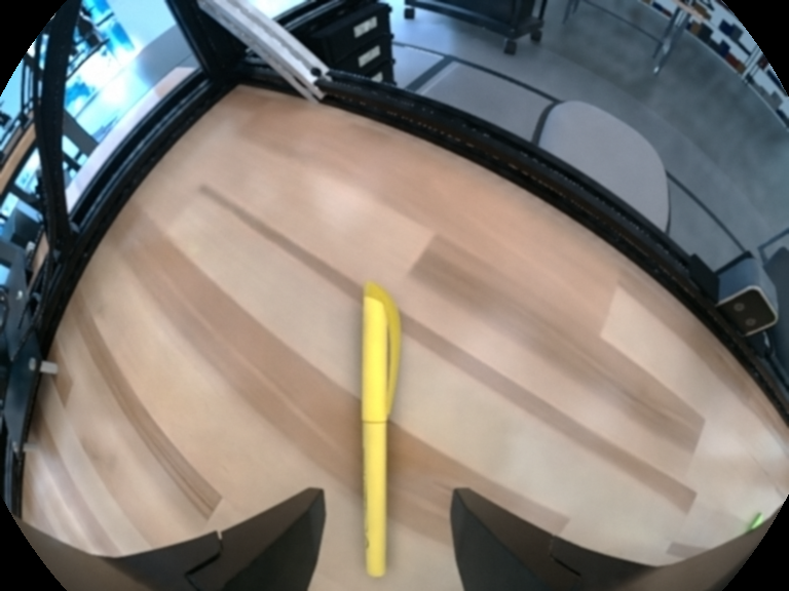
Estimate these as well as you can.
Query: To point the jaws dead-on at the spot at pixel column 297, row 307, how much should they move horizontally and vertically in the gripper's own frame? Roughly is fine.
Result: left 4cm / up 6cm
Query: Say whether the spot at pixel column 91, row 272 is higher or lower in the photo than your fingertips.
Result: higher
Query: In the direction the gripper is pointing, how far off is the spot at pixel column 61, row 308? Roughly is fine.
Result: 8cm
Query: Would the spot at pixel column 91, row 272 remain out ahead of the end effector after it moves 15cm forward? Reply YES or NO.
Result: NO
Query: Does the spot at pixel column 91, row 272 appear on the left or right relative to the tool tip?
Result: left
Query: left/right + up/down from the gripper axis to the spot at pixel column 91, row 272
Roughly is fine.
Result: left 24cm / up 8cm
